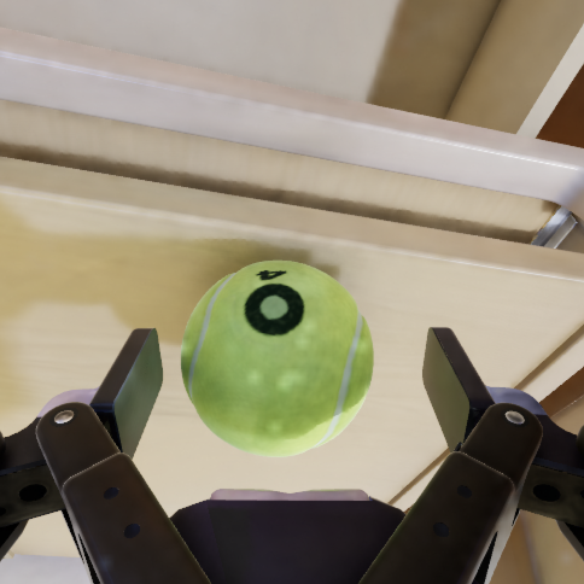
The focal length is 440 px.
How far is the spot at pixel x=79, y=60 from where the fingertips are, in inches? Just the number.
4.9
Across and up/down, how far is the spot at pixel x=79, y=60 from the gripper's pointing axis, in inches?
left 3.1 / up 3.4
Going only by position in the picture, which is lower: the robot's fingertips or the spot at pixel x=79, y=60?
the robot's fingertips
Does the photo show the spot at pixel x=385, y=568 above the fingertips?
no
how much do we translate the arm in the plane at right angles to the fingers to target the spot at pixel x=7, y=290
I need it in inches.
left 4.6 / up 0.0
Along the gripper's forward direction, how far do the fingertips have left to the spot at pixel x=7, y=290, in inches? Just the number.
1.1
